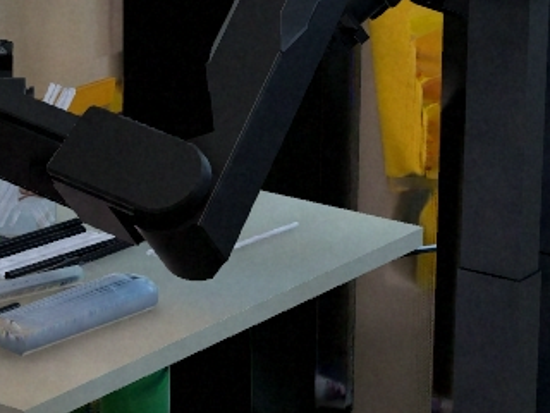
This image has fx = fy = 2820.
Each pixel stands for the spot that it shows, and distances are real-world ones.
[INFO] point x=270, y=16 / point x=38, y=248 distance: 1.0 meters
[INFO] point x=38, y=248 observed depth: 3.6 meters
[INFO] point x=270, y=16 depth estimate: 2.7 meters
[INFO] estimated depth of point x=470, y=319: 3.0 meters
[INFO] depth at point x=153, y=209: 2.6 meters
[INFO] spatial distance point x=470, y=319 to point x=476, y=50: 0.3 meters
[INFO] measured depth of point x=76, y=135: 2.7 meters
